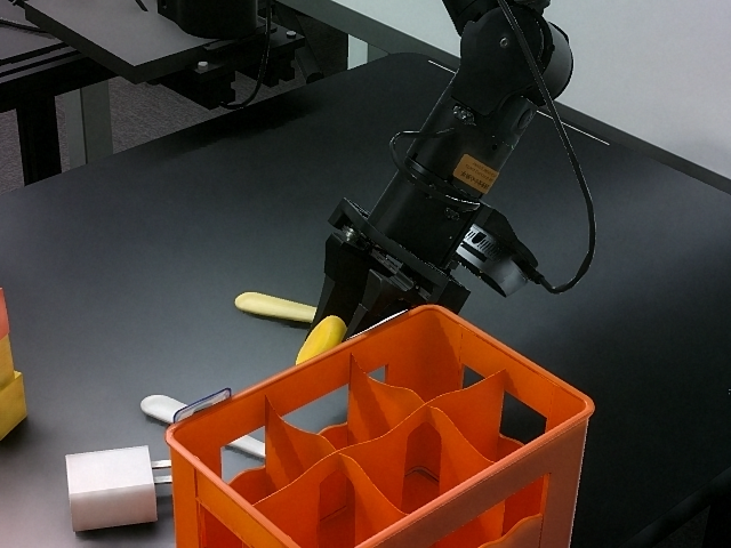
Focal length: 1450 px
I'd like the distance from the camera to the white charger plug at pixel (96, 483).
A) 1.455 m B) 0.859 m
B
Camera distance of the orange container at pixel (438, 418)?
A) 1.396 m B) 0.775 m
B
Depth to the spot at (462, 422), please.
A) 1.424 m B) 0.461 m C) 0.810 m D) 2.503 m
C
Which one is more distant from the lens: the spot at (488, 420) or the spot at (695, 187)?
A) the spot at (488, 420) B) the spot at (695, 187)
B
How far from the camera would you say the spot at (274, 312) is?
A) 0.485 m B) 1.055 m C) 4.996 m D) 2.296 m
B
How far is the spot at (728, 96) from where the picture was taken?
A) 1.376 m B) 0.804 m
A
